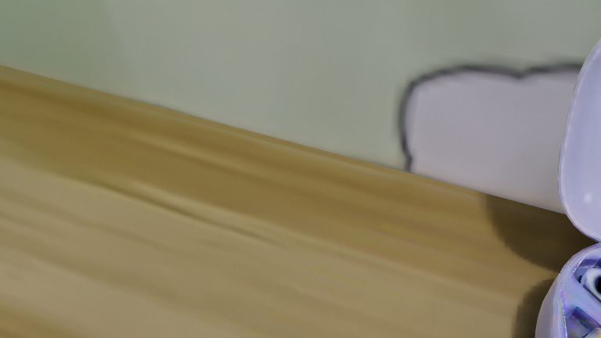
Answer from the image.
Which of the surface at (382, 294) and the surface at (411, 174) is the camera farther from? The surface at (411, 174), it's more distant.
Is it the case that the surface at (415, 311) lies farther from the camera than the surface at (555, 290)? yes
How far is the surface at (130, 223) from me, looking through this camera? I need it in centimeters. It's 33.7 cm away.
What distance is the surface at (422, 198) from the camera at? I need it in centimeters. I'd say 33.4 cm.
